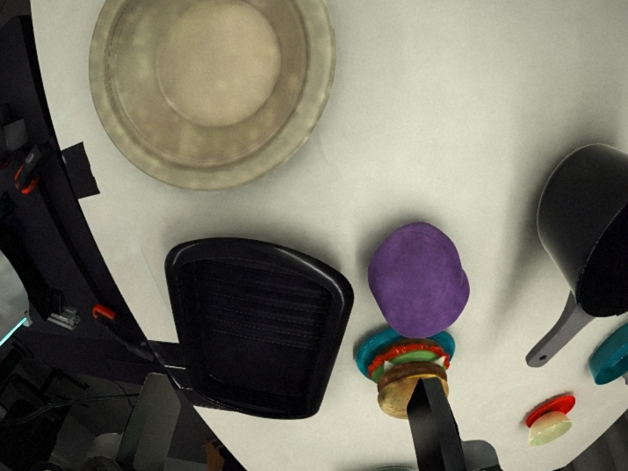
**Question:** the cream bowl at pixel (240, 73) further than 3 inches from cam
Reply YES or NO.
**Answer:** YES

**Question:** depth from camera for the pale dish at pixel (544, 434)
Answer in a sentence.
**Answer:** I'd say 14.7 inches.

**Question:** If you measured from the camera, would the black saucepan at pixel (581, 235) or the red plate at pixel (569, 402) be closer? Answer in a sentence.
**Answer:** The black saucepan is closer.

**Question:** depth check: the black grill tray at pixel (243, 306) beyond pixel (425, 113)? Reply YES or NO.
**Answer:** YES

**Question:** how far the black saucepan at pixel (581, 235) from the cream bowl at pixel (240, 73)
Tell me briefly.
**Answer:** Looks like 9.4 inches.

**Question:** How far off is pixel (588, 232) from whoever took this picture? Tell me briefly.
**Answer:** 5.6 inches from the camera.

